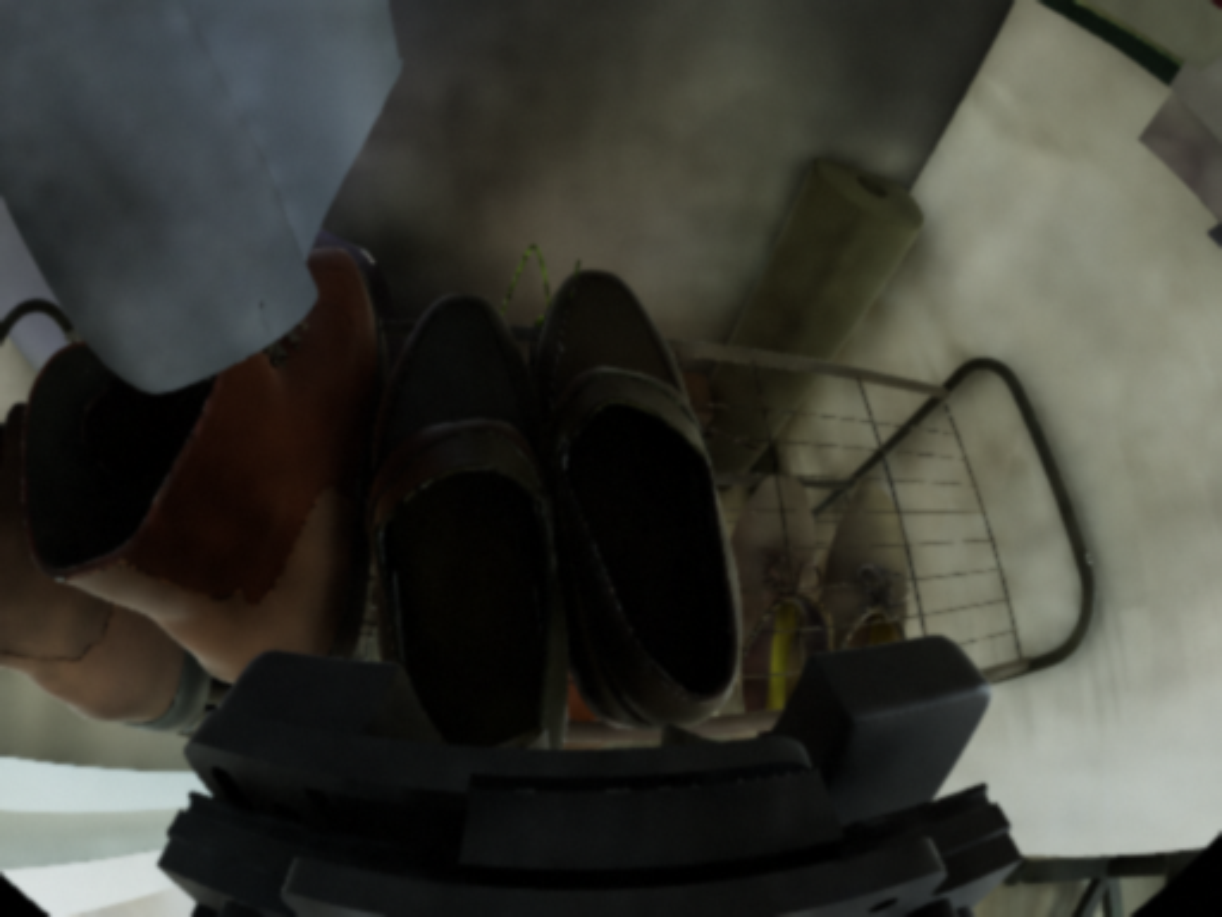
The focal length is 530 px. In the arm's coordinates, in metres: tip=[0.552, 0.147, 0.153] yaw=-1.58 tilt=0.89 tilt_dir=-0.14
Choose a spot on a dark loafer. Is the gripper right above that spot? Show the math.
Dark loafer: pixel (667, 653)
Where the gripper would land: (566, 737)
Gap right in the image ≈ 0.050 m
Gap up in the image ≈ 0.042 m
Image right, in the arm's axes = (cos(yaw), sin(yaw)) = (cos(-1.58), sin(-1.58)) = (-0.009, -1.000)
Image up, in the arm's axes = (-sin(yaw), cos(yaw)) = (1.000, -0.009)
Move = gap right × image right + gap up × image up = 0.050 × (-0.009, -1.000) + 0.042 × (1.000, -0.009) = (0.042, -0.050) m
New position = tip + move = (0.552, 0.147) + (0.042, -0.050) = (0.594, 0.097) m
Length of the move = √(0.042² + (-0.050)²) = 0.065 m
Lined up (within 0.02 m)? 0.065 ≥ 0.02, so no
